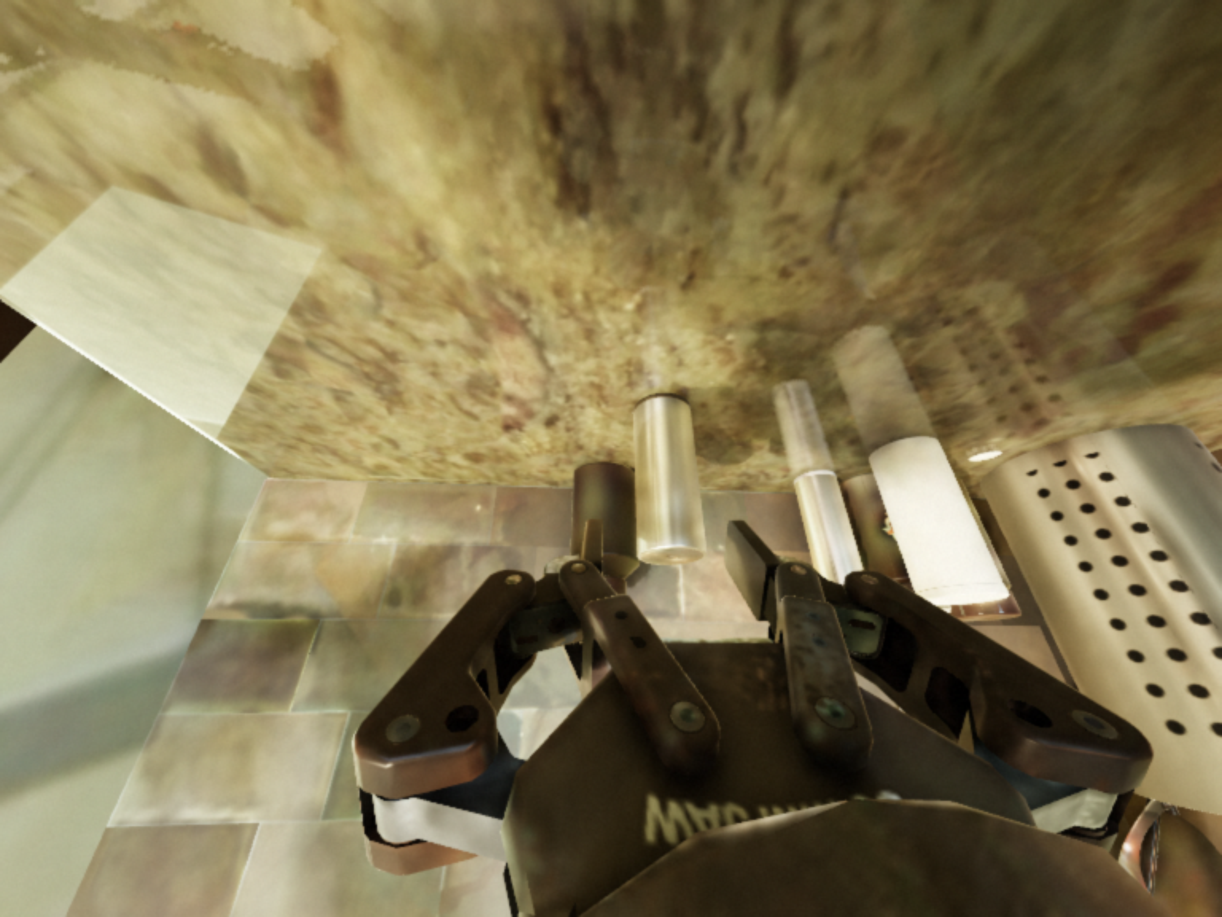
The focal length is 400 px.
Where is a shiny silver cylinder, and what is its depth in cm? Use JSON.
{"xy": [670, 487], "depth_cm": 17.7}
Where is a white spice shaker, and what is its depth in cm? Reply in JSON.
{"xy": [930, 494], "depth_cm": 22.3}
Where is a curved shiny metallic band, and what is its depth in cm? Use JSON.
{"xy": [1132, 857], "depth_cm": 19.9}
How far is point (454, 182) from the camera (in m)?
0.12
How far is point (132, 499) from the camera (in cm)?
28.8
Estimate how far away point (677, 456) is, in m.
0.18
